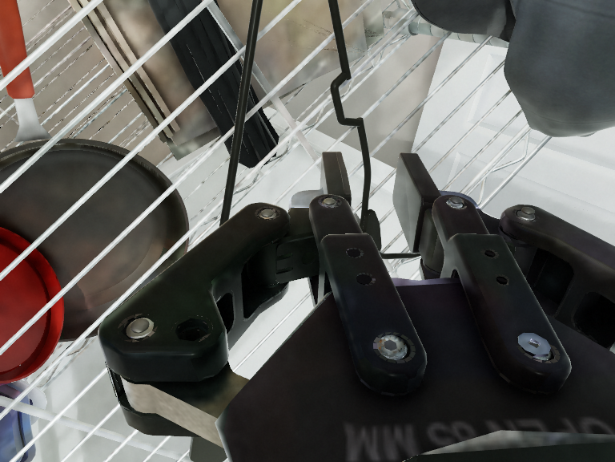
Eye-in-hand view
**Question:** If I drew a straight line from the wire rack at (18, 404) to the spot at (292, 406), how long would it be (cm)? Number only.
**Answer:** 26.7

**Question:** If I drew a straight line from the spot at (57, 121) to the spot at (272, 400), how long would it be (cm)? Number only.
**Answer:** 121.7

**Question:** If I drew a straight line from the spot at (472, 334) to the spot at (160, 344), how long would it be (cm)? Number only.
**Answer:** 6.0

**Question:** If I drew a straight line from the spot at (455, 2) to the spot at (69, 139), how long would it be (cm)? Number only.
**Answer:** 37.9

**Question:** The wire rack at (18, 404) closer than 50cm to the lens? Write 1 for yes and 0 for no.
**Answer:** 1

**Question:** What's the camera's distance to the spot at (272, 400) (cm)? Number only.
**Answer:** 7.4

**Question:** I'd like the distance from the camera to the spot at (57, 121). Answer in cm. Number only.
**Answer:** 108.4

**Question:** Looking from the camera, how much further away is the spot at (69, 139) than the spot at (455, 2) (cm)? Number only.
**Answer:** 16.6

